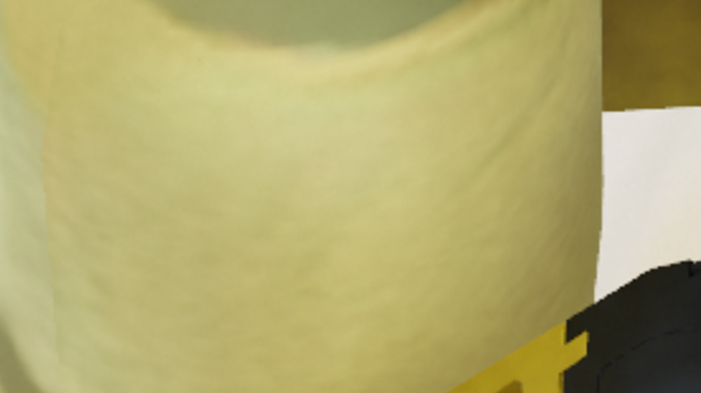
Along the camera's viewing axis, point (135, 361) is 70.2 cm out.
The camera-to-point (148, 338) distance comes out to 69.9 cm.
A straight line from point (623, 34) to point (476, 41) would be 8.9 cm long.
